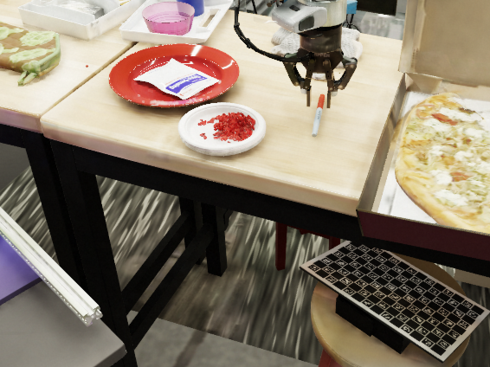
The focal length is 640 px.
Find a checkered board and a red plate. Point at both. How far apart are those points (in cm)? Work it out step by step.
Checkered board: at (431, 323), depth ~ 117.9 cm
Red plate: at (125, 89), depth ~ 125.8 cm
Offset across the image ~ 73.1 cm
Depth offset = 125.8 - 117.9 = 7.9 cm
Total distance = sqrt(offset across the image**2 + depth offset**2) = sqrt(73.1**2 + 7.9**2) = 73.5 cm
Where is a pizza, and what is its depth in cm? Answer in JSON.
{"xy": [443, 172], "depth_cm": 108.1}
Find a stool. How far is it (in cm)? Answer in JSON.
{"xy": [340, 343], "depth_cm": 118.5}
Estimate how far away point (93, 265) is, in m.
1.42
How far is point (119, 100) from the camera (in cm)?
125.9
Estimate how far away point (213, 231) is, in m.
2.02
